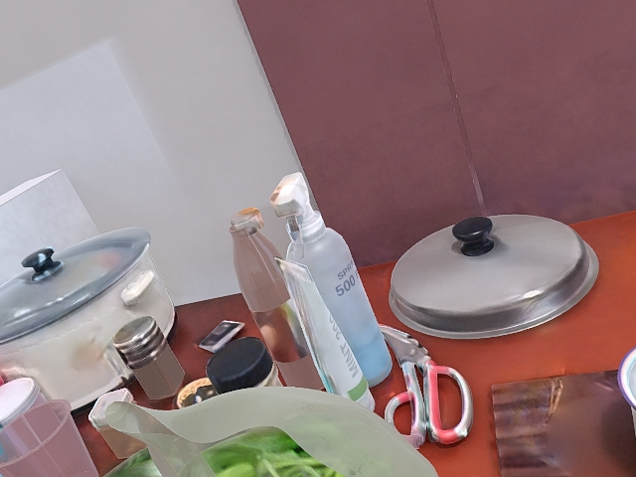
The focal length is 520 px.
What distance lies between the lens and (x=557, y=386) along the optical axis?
0.480 m

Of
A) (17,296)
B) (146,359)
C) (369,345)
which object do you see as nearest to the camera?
(369,345)

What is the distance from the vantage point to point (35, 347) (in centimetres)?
66.4

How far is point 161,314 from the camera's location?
0.802 metres

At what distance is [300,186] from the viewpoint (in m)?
0.516

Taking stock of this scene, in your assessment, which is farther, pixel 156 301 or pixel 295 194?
pixel 156 301

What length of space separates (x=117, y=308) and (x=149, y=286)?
0.173 feet

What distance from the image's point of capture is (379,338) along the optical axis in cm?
56.7

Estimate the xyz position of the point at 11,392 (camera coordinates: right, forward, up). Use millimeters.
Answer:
(-372, 619, -187)

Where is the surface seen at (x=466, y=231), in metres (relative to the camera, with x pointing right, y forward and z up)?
(0.178, 0.637, 0.009)

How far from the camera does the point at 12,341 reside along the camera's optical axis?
654 mm

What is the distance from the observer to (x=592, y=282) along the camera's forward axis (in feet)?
1.959

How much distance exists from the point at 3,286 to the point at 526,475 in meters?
0.749

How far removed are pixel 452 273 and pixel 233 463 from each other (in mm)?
336

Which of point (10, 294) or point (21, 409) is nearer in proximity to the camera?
point (21, 409)

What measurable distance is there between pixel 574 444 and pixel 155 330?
18.91 inches

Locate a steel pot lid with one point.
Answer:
(489, 289)

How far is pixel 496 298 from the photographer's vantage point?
1.921 ft
